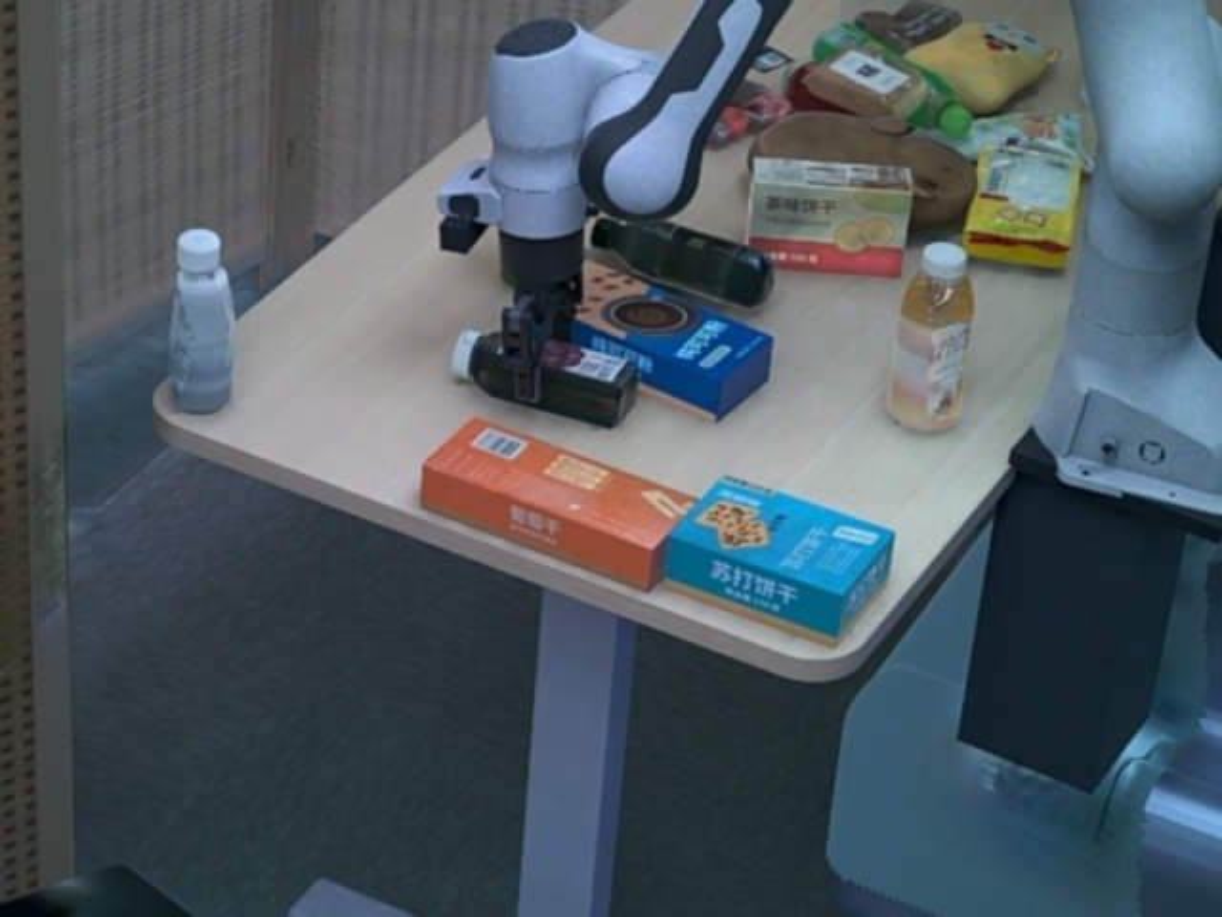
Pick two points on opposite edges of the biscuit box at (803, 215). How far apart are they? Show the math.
Actual size ≈ 15.1 cm
Opposite edges: (748, 211), (906, 223)
Size in the image = √((906 − 748)² + (223 − 211)²) = 158 px
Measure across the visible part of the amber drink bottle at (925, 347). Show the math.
Actual size ≈ 6.7 cm
Opposite edges: (894, 343), (967, 353)
Size in the image = √((967 − 894)² + (353 − 343)²) = 74 px
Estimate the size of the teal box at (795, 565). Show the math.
Actual size ≈ 18.0 cm
Opposite edges: (677, 525), (880, 595)
Size in the image = √((880 − 677)² + (595 − 525)²) = 215 px
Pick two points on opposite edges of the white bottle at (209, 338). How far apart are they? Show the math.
Actual size ≈ 5.6 cm
Opposite edges: (170, 337), (234, 340)
Size in the image = √((234 − 170)² + (340 − 337)²) = 64 px
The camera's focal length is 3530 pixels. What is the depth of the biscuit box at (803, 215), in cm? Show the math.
Depth = focal length × actual size / size in the image = 3530 × 15.1 / 158 = 337.4 cm
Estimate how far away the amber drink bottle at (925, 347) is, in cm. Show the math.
Depth = focal length × actual size / size in the image = 3530 × 6.7 / 74 = 319.6 cm
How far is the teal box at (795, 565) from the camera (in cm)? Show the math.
Depth = focal length × actual size / size in the image = 3530 × 18.0 / 215 = 295.5 cm
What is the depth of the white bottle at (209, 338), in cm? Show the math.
Depth = focal length × actual size / size in the image = 3530 × 5.6 / 64 = 308.9 cm
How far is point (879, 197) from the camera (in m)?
3.340
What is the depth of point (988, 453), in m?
3.158
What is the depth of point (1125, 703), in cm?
329.6
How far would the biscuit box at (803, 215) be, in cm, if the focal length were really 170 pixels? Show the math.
Depth = focal length × actual size / size in the image = 170 × 15.1 / 158 = 16.2 cm
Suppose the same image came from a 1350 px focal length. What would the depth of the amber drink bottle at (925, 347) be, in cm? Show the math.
Depth = focal length × actual size / size in the image = 1350 × 6.7 / 74 = 122.2 cm
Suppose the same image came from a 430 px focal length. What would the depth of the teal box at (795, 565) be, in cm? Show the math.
Depth = focal length × actual size / size in the image = 430 × 18.0 / 215 = 36.0 cm
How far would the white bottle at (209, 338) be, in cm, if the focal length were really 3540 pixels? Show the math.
Depth = focal length × actual size / size in the image = 3540 × 5.6 / 64 = 309.8 cm
